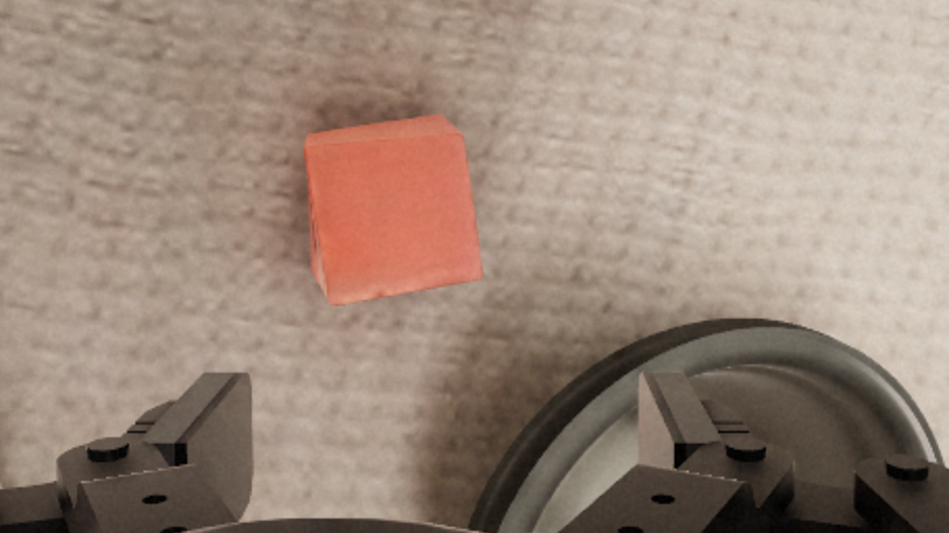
Prompt: Determine how far the end effector tips are from the red orange cube @ (x=408, y=217). Use centimeters. Format: JSON
Response: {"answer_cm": 8.0}

Prompt: In camera terms, does the TCP go up or down to point at the surface at (x=200, y=23)? Format: JSON
Response: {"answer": "up"}

Prompt: How far in front of the tool tip does the surface at (x=200, y=23) sit along the tool axis, ignoring sideways offset? Use centimeters. Format: JSON
Response: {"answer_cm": 9.7}

Prompt: Which side of the fingers is the surface at (x=200, y=23) on, and how far over? Use centimeters. Format: JSON Use signs: + is left.
Response: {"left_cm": 6.3}

